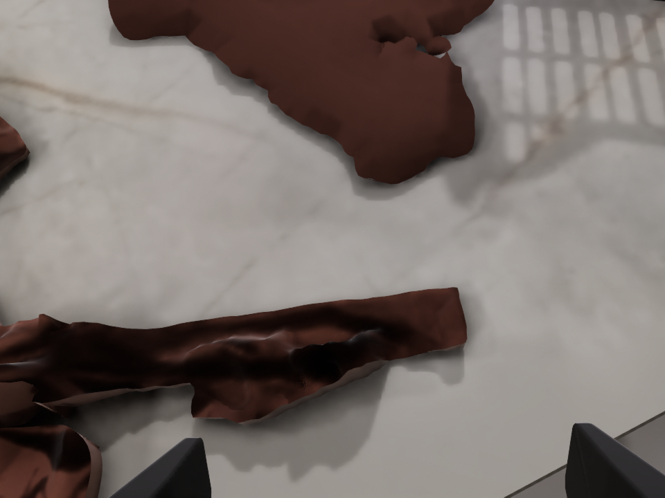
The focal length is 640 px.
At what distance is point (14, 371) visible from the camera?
278mm

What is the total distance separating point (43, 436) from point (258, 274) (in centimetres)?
12.4

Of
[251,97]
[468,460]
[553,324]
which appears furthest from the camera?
[251,97]

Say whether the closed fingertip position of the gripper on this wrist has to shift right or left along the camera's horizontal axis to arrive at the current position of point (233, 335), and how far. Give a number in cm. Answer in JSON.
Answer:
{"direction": "left", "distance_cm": 5.8}

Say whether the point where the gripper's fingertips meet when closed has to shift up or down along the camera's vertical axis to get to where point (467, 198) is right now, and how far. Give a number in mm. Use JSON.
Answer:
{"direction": "up", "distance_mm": 65}

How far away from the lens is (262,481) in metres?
0.293

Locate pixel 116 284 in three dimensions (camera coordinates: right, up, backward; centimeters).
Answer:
(-11.5, -1.9, -34.9)

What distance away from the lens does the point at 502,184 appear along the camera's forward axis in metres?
0.361

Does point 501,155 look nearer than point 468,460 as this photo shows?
No

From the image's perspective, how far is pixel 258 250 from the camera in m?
0.352

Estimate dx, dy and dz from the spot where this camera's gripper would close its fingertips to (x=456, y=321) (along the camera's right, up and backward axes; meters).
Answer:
(0.051, 0.001, -0.198)

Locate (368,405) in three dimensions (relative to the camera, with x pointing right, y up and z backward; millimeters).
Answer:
(17, -75, -306)

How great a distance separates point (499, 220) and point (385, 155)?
0.072 meters

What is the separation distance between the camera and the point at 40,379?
290 millimetres

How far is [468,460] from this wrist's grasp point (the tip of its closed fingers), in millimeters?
197

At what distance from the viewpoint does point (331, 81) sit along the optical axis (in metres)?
0.375

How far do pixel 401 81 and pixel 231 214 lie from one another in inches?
4.87

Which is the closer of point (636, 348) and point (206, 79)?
point (636, 348)

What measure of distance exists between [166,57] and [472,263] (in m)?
0.244

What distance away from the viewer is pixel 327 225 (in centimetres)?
35.7

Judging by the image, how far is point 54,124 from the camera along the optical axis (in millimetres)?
407

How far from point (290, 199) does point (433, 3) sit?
16.2 cm

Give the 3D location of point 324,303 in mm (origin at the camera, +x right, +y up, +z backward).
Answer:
(-4, -28, -331)

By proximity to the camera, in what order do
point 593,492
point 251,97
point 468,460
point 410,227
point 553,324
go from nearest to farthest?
point 593,492
point 468,460
point 553,324
point 410,227
point 251,97

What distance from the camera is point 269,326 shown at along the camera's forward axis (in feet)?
1.073

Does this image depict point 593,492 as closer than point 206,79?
Yes

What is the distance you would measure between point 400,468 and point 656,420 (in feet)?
3.467
